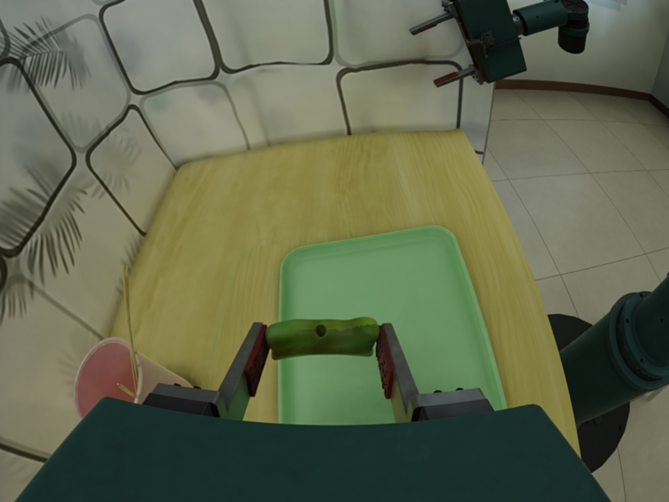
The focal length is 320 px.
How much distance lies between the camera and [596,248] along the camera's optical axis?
1124 mm

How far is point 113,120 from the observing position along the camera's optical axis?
42.2 cm

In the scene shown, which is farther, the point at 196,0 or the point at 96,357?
the point at 196,0

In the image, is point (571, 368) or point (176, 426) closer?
point (176, 426)

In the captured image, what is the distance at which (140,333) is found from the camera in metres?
0.379

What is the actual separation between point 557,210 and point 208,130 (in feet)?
5.010

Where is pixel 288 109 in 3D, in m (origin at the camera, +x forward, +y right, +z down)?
(0.531, -0.083, -0.254)

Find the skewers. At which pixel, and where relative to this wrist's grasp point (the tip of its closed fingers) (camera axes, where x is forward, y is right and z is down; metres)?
[125,293], offset (0.024, -0.139, -0.017)

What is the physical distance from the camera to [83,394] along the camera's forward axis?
0.222 m

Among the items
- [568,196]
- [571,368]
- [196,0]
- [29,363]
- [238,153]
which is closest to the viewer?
[29,363]

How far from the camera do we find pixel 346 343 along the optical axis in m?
0.153

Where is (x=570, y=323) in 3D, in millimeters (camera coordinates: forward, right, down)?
(715, 668, 205)

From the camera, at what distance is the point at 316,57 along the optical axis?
447 mm

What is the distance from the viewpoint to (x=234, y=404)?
0.106 m

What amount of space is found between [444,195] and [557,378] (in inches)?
11.52

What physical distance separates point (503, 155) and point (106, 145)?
5.977 ft

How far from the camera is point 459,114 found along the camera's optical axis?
0.523 meters

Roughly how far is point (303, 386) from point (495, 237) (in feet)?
0.983
